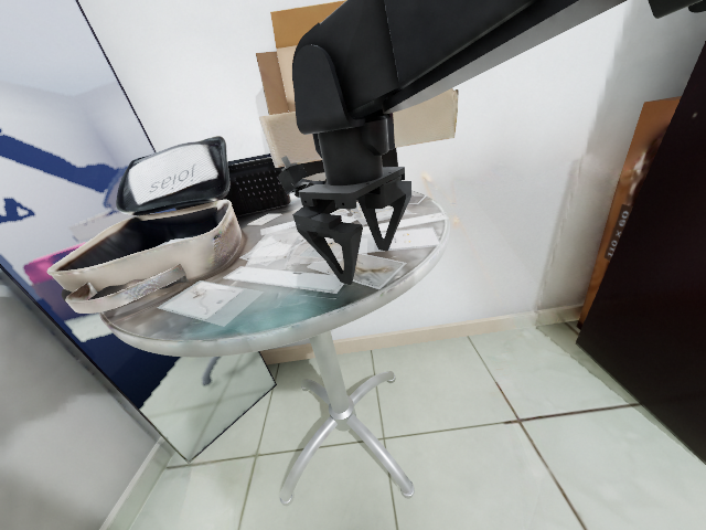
Q1. Tell me whether the white necklace card @ (201, 304) is closer to the camera than the container @ (130, 243). Return JSON.
A1. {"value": true}

Q2. distance from camera to the long white card @ (333, 282)? Use inches. No need to be exact. Return JSON.
A2. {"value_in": 12}

Q3. From this vantage point, how far off is pixel (669, 405)? Use inches. No need to be exact. Return JSON.
A3. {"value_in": 29}

Q4. Does pixel (276, 202) fall at a range of less than 40 inches from the camera? Return JSON.
A4. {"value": true}

Q5. Can you see whether pixel (374, 145) or pixel (703, 114) is farther from the camera? Return JSON.
A5. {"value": "pixel (703, 114)"}

